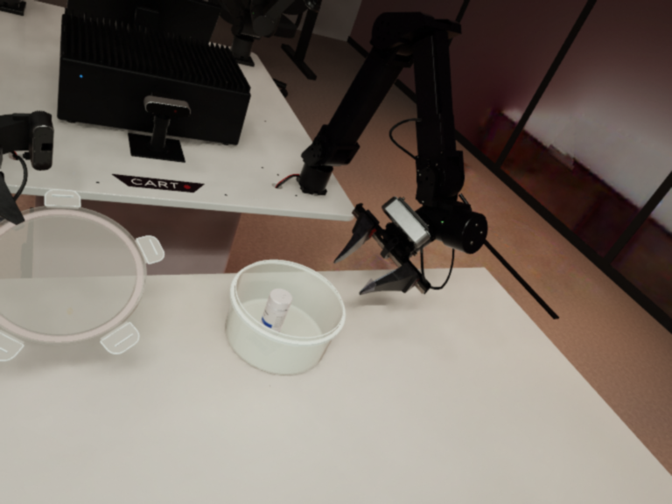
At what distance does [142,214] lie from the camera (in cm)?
110.5

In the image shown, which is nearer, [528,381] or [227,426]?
[227,426]

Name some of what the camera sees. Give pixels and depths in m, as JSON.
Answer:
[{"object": "round plastic tub", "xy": [300, 354], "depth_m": 0.670}, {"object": "black computer", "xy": [219, 89], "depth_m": 1.058}]

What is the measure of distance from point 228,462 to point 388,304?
404mm

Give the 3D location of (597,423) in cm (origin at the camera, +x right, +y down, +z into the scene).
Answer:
(40.8, 26.9, 82.9)

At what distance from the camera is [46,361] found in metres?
0.59

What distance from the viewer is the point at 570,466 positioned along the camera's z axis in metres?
0.74

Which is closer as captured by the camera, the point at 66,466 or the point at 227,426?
the point at 66,466

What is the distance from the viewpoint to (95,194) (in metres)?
0.87

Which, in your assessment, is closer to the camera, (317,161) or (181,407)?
(181,407)

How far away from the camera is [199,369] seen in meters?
0.66

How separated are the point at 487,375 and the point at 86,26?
98.7cm

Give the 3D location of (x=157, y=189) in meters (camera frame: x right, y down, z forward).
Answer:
(-0.314, -0.110, 0.934)

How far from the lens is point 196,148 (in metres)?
1.10

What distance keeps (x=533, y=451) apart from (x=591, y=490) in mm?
87

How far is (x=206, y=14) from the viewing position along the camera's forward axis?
1.29m

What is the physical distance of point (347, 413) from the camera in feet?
2.23

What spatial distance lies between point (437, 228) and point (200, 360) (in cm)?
40.3
